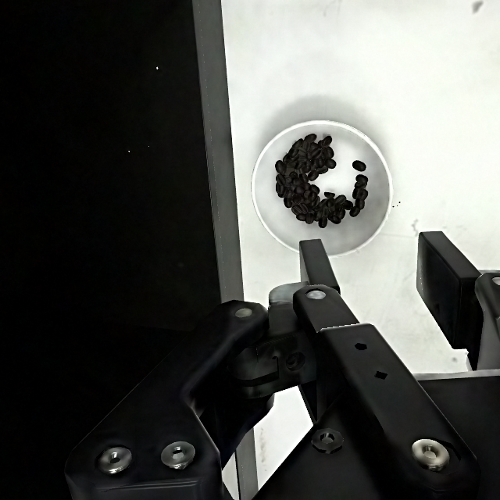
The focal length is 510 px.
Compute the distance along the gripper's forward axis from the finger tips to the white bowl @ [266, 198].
~277 mm.
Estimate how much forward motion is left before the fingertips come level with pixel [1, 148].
~305 mm.
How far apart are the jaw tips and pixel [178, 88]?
~269 mm.
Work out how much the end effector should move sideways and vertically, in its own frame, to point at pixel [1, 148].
270 mm to the left, 25 mm down.
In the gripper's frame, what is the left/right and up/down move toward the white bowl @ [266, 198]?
28 mm to the left, 63 mm down.
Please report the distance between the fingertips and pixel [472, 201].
~297 mm.
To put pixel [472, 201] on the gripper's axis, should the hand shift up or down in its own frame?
Down.
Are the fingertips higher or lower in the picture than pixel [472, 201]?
Lower.
